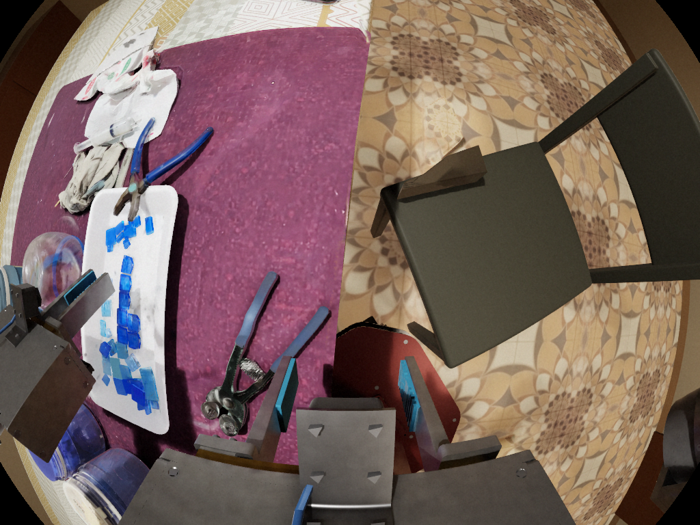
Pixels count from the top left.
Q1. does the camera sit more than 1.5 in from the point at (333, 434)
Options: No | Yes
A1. Yes

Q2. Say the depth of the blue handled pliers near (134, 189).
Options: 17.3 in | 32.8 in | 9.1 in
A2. 9.1 in

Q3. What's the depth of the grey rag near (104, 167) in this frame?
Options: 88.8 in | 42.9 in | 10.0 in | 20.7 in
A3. 10.0 in

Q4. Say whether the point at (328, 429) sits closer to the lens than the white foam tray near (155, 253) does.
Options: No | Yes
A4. Yes

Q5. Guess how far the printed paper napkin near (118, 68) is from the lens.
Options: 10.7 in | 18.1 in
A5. 10.7 in

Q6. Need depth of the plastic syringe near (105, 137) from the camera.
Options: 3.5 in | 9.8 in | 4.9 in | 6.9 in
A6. 9.8 in

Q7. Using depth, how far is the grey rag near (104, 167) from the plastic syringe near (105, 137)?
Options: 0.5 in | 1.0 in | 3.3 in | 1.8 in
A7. 1.8 in

